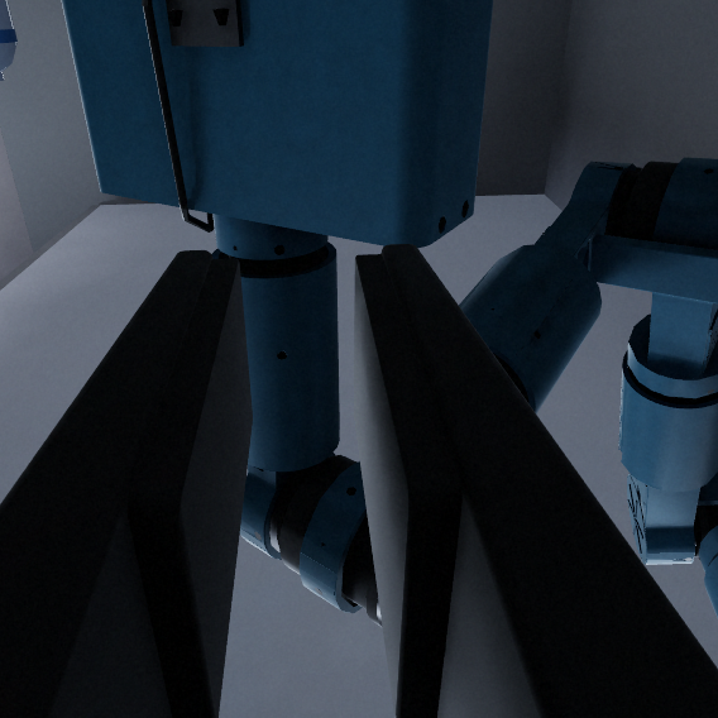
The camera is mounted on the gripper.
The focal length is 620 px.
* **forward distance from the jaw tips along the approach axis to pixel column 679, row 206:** 11.4 inches
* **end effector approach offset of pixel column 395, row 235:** 4.1 inches
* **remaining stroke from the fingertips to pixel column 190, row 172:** 5.8 inches
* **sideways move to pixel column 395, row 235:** right by 1.1 inches
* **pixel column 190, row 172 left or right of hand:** left
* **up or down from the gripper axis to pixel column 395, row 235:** down
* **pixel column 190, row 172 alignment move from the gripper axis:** left by 1.5 inches, then down by 0.5 inches
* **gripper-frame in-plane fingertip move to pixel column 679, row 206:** right by 8.7 inches, then down by 2.5 inches
